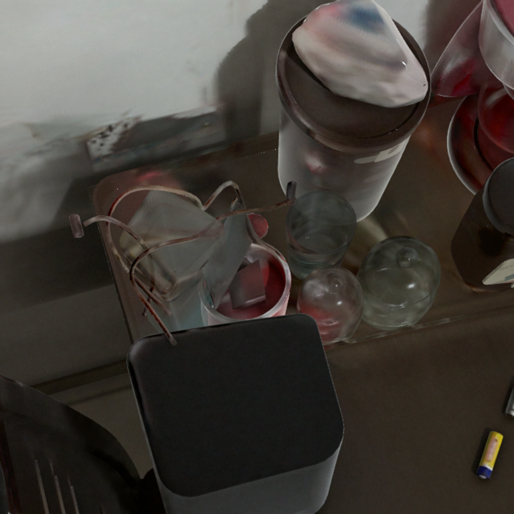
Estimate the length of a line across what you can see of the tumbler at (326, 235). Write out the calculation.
Physical span ~ 7.1 cm
Edge pixels: (285, 235), (354, 235)
Span in pixels = 354 - 285 = 69 px
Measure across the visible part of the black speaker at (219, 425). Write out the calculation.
Physical span ~ 17.4 cm
Edge pixels: (144, 437), (339, 407)
Span in pixels = sqrt((339 - 144)**2 + (437 - 407)**2) = 197 px
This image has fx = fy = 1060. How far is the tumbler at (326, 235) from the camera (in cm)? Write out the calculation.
Distance = focal length * physical span / span in pixels = 1060 * 7.1 / 69 = 109.1 cm
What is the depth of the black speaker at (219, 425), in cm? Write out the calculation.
Distance = focal length * physical span / span in pixels = 1060 * 17.4 / 197 = 93.6 cm
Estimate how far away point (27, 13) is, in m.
0.988
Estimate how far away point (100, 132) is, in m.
1.214
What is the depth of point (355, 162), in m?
1.071
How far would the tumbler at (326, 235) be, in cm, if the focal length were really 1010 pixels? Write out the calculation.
Distance = focal length * physical span / span in pixels = 1010 * 7.1 / 69 = 103.9 cm
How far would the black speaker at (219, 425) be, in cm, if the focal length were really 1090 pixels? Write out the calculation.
Distance = focal length * physical span / span in pixels = 1090 * 17.4 / 197 = 96.3 cm
